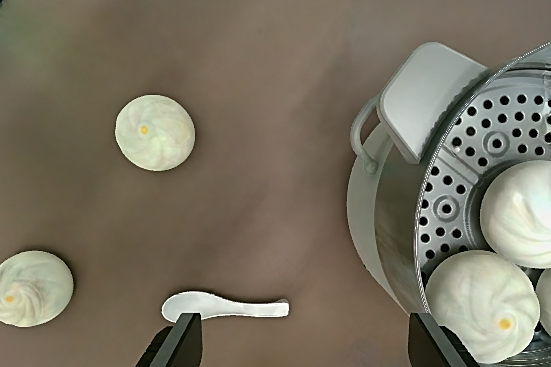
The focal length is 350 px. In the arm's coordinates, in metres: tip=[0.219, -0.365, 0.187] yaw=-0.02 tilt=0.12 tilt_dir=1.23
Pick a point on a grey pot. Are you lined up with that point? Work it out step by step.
Grey pot: pixel (365, 190)
Where the gripper would land: (291, 221)
Offset right in the image ≈ 0.063 m
Offset up in the image ≈ 0.044 m
Image right, in the arm's axes = (cos(yaw), sin(yaw)) = (cos(-0.02), sin(-0.02)) = (1.000, -0.020)
Image up, in the arm's axes = (-sin(yaw), cos(yaw)) = (0.020, 1.000)
Move = offset right × image right + offset up × image up = 0.063 × (1.000, -0.020) + 0.044 × (0.020, 1.000) = (0.064, 0.043) m
Goal = tip + move = (0.219, -0.365) + (0.064, 0.043) = (0.283, -0.322) m
Distance to move = √(0.064² + 0.043²) = 0.077 m
Lined up (within 0.02 m)? 0.077 ≥ 0.02, so no
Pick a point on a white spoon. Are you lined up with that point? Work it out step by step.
White spoon: pixel (207, 309)
Where the gripper would land: (291, 221)
Offset right in the image ≈ -0.097 m
Offset up in the image ≈ -0.102 m
Image right, in the arm's axes = (cos(yaw), sin(yaw)) = (cos(-0.02), sin(-0.02)) = (1.000, -0.020)
Image up, in the arm's axes = (-sin(yaw), cos(yaw)) = (0.020, 1.000)
Move = offset right × image right + offset up × image up = -0.097 × (1.000, -0.020) + (-0.102) × (0.020, 1.000) = (-0.099, -0.100) m
Goal = tip + move = (0.219, -0.365) + (-0.099, -0.100) = (0.120, -0.465) m
Distance to move = √((-0.099)² + (-0.100)²) = 0.141 m
Lined up (within 0.02 m)? 0.141 ≥ 0.02, so no
